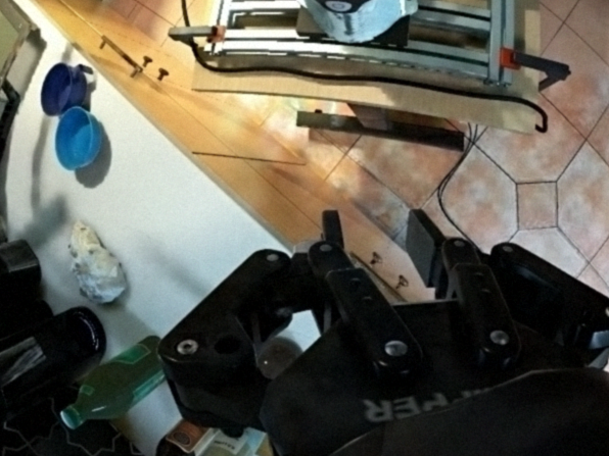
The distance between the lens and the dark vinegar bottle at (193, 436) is 47.2 cm.
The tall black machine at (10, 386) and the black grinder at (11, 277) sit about 25.3 cm from each other.
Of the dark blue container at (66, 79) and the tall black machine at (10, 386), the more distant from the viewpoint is the dark blue container.
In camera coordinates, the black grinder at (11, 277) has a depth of 59.4 cm.
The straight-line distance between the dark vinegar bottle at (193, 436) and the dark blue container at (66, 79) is 71.1 cm.
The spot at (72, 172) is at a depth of 60.7 cm.
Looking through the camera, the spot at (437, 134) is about 118.2 cm away.
